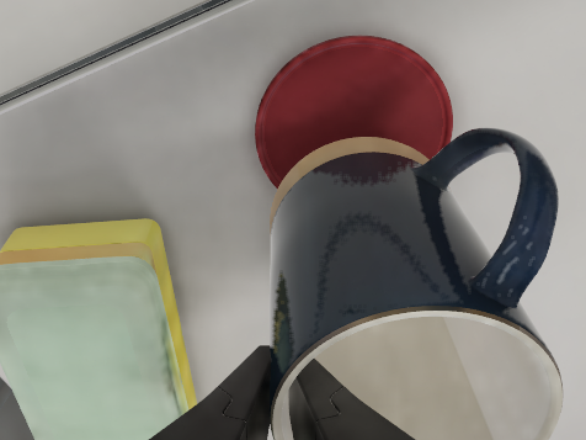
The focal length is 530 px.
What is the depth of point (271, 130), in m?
0.24
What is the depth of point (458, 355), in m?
0.19
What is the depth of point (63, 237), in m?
0.26
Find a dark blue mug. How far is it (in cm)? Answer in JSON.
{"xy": [443, 358], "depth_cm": 19.4}
